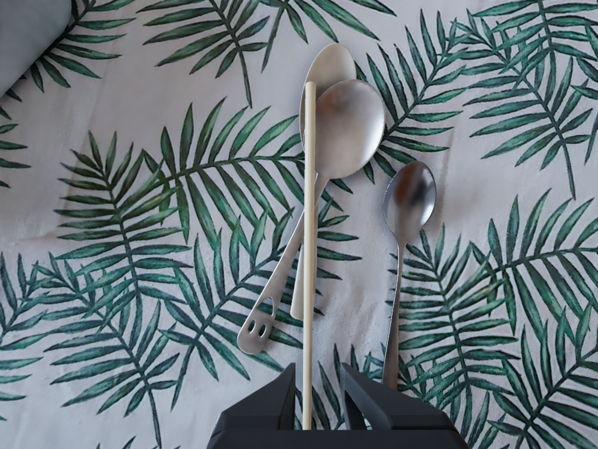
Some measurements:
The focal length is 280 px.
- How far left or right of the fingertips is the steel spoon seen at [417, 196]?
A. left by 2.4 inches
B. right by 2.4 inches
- B.
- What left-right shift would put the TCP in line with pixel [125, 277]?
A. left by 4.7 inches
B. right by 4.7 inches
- A.
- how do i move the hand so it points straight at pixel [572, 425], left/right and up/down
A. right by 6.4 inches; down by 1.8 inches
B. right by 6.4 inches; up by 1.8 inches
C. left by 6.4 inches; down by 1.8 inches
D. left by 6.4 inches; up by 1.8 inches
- A.
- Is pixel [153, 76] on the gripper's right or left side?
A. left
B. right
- A.
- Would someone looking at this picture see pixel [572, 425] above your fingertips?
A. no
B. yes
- A.
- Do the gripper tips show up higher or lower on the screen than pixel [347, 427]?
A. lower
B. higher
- B.
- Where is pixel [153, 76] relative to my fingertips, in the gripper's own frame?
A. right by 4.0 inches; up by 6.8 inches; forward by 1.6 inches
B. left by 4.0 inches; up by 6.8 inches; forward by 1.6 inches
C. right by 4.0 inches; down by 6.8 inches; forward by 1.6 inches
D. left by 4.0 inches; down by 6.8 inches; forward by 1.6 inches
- B.
